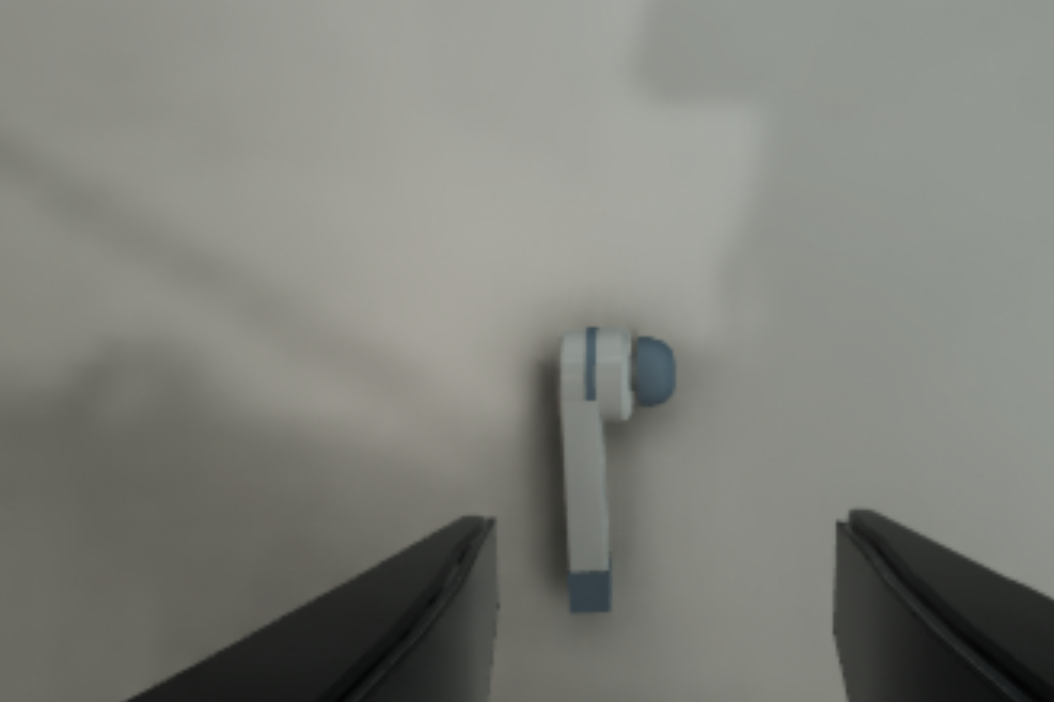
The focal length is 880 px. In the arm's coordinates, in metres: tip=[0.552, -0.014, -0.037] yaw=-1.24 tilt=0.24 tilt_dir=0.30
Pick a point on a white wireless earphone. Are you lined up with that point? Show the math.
White wireless earphone: at (581, 392)
Where the gripper would land: (660, 468)
Gap right in the image ≈ -0.012 m
Gap up in the image ≈ 0.012 m
Image right, in the arm's axes = (cos(yaw), sin(yaw)) = (cos(-1.24), sin(-1.24)) = (0.325, -0.946)
Image up, in the arm's axes = (-sin(yaw), cos(yaw)) = (0.946, 0.325)
Move = gap right × image right + gap up × image up = -0.012 × (0.325, -0.946) + 0.012 × (0.946, 0.325) = (0.007, 0.015) m
New position = tip + move = (0.552, -0.014) + (0.007, 0.015) = (0.559, 0.001) m
Length of the move = √(0.007² + 0.015²) = 0.017 m
Lined up (within 0.02 m)? 0.017 < 0.02, so yes
